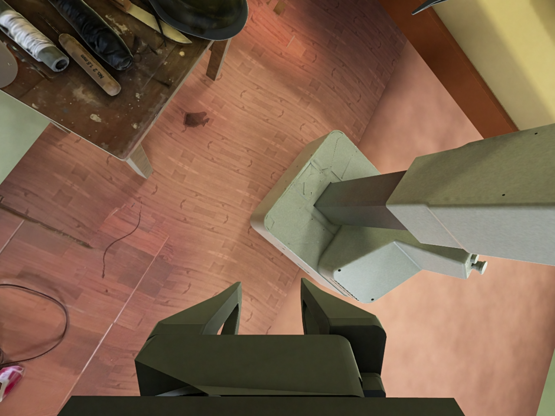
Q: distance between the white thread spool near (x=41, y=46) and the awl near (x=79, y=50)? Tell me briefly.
Around 1.6 inches.
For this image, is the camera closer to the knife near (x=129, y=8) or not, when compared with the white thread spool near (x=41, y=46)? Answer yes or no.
No
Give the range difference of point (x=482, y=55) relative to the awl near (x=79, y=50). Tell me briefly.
I'd say 25.1 inches.
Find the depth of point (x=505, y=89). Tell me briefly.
Looks like 41.6 inches.
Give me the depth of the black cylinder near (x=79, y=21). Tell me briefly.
14.0 inches from the camera.
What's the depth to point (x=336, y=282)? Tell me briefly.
Approximately 37.8 inches.
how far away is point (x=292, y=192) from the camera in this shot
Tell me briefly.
It's about 39.6 inches away.
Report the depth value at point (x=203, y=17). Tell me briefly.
16.1 inches from the camera.
